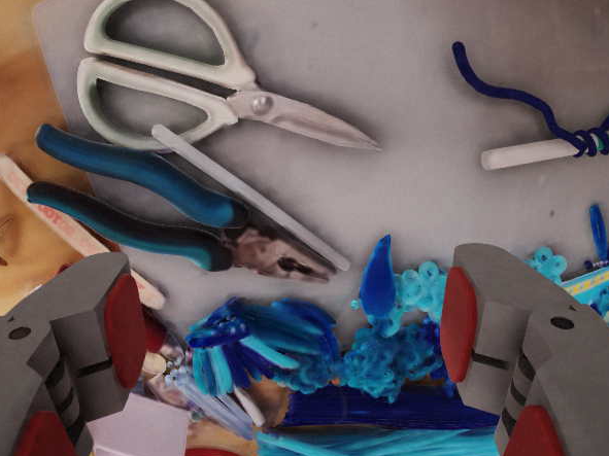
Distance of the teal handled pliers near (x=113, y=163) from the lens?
187 mm
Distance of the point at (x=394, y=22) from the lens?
186 mm
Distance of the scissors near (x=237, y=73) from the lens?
181 mm
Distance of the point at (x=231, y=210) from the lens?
215 mm
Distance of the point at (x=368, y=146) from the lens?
217 mm
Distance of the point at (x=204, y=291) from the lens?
264 mm
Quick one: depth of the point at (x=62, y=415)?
74 mm
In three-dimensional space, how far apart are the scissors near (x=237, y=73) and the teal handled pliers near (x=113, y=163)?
79 mm
